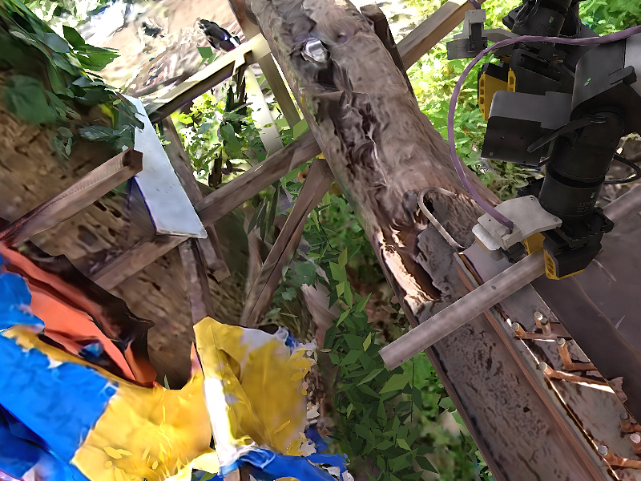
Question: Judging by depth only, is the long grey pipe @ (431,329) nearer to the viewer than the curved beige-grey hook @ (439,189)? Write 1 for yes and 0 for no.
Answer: 1

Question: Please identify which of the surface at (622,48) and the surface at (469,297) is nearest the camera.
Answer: the surface at (622,48)

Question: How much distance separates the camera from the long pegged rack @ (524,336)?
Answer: 71.8 centimeters

